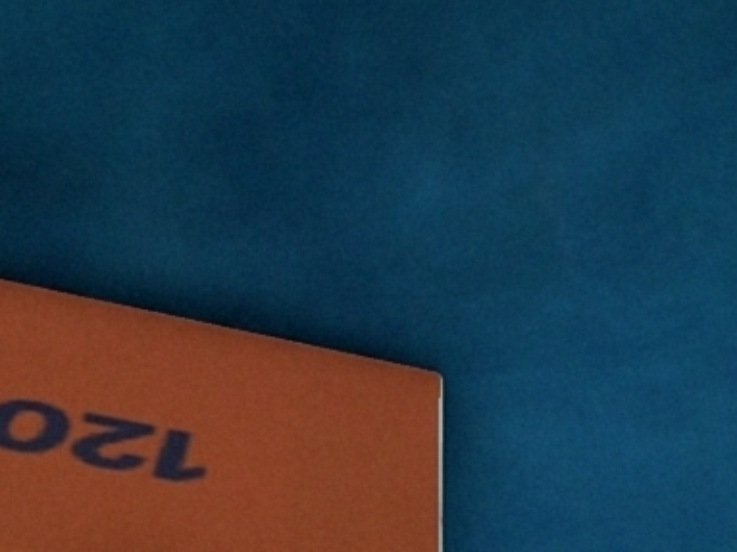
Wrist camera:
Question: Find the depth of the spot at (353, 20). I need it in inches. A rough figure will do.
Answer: 6 in

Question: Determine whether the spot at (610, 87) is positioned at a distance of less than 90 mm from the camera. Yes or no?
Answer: no

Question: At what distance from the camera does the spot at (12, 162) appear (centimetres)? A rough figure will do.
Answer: 16 cm

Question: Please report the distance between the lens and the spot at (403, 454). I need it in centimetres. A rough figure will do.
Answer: 15 cm

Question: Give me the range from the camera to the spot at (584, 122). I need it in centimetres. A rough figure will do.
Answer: 15 cm

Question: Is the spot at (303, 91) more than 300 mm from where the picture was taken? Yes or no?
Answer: no

